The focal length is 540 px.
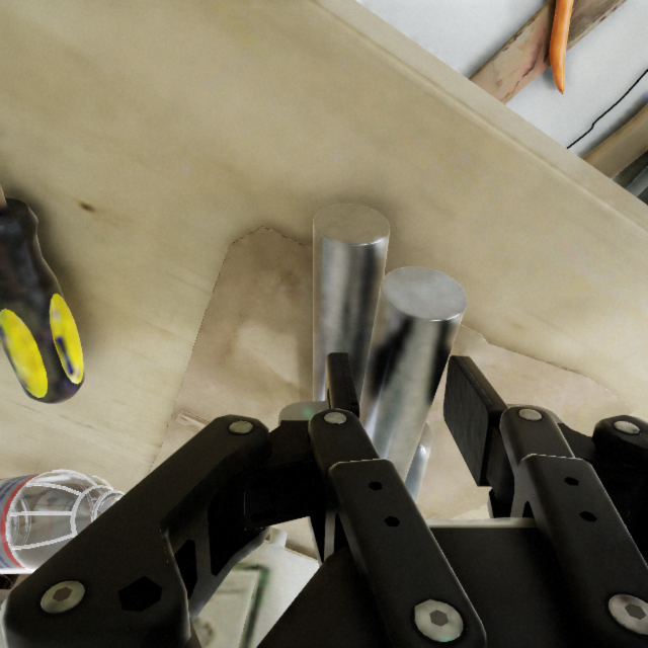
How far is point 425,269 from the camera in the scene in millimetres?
139

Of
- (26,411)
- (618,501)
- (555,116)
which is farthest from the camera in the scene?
(555,116)

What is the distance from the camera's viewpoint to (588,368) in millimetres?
200

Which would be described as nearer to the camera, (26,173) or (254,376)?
(26,173)

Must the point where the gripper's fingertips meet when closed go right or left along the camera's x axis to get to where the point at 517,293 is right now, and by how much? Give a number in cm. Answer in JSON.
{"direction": "right", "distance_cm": 4.3}

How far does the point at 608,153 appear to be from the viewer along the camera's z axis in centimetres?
32.7

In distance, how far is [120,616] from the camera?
6.9cm

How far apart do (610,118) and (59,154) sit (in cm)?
30.6

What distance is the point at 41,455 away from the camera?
1.039 ft

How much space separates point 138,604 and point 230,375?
0.159 m

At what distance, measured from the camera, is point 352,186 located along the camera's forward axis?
162 millimetres

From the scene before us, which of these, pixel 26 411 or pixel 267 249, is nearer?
pixel 267 249

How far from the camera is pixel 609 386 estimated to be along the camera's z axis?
0.205 metres

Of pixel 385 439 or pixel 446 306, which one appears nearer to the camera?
pixel 446 306

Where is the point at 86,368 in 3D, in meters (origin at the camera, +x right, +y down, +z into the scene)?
(-0.108, 0.020, 0.248)

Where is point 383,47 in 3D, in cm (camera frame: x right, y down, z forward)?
(1.5, -6.9, 13.5)

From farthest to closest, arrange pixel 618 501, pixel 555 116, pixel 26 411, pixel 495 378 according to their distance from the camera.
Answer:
pixel 555 116, pixel 26 411, pixel 495 378, pixel 618 501

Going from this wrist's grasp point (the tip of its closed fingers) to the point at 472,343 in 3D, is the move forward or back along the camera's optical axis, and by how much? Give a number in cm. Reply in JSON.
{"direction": "forward", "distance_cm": 2.9}

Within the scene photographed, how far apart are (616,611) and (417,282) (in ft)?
0.273

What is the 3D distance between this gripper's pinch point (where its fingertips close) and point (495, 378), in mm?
60

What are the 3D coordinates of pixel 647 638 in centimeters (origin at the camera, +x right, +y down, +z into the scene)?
(3.8, 3.7, 6.4)

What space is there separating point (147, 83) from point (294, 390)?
0.130 meters

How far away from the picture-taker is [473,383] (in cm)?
14.4

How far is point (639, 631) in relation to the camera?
6.5 centimetres

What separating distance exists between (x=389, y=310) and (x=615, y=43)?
0.870 ft

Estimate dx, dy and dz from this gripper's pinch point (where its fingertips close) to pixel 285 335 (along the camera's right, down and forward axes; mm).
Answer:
(-37, -13, 41)

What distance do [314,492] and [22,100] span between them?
0.456 ft
